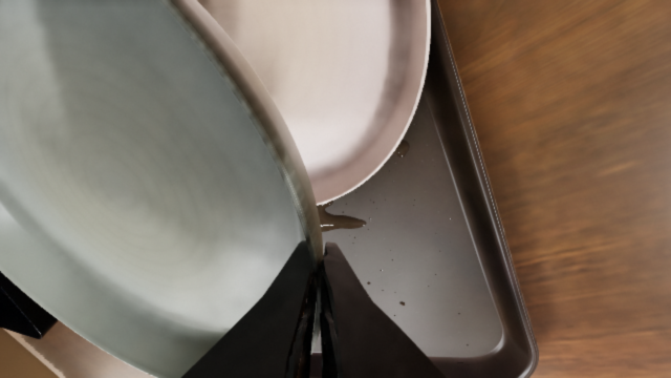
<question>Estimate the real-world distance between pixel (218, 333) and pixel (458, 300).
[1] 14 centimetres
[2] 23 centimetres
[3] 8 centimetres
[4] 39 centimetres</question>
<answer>[1]</answer>
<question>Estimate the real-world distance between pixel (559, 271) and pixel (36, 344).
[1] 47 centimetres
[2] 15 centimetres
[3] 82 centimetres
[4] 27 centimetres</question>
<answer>[3]</answer>
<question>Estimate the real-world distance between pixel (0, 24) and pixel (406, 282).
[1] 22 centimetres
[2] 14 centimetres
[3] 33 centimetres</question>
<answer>[1]</answer>
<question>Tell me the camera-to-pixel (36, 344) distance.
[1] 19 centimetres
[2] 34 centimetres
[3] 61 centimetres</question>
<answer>[3]</answer>
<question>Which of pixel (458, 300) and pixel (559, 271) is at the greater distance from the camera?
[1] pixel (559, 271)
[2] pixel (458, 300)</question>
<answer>[2]</answer>
